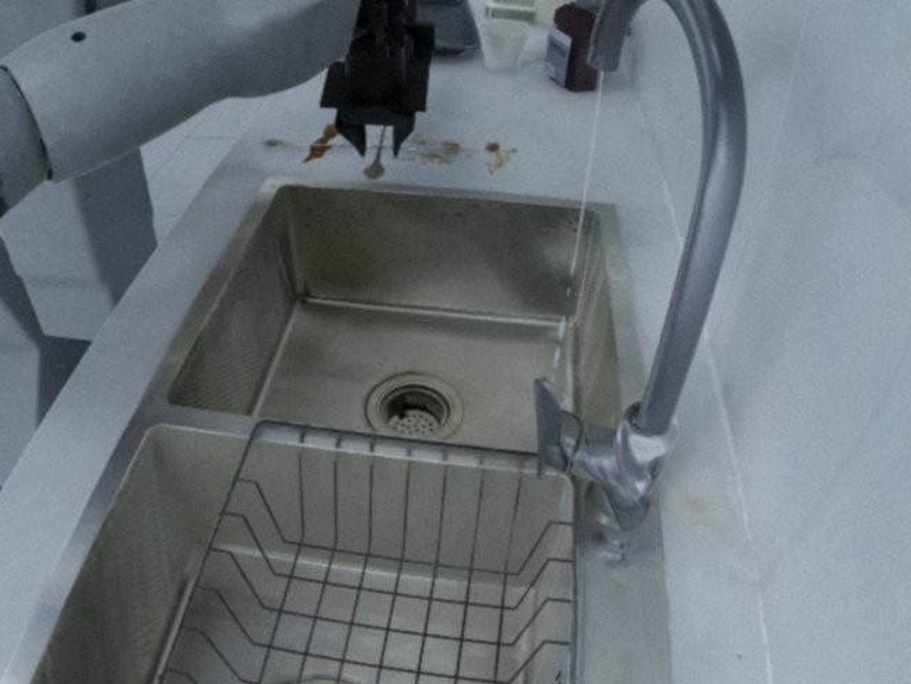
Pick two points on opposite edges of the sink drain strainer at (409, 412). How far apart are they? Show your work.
True size ≈ 7.3 cm
Edge pixels: (382, 412), (446, 412)
Size in pixels = 446 - 382 = 64 px
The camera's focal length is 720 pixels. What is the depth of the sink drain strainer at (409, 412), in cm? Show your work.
Depth = focal length * true size / size in pixels = 720 * 7.3 / 64 = 82.1 cm
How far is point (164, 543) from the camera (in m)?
0.608
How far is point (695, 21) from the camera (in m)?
0.313
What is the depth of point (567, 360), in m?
0.870
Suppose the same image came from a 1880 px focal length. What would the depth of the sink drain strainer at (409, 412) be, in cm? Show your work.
Depth = focal length * true size / size in pixels = 1880 * 7.3 / 64 = 214.4 cm
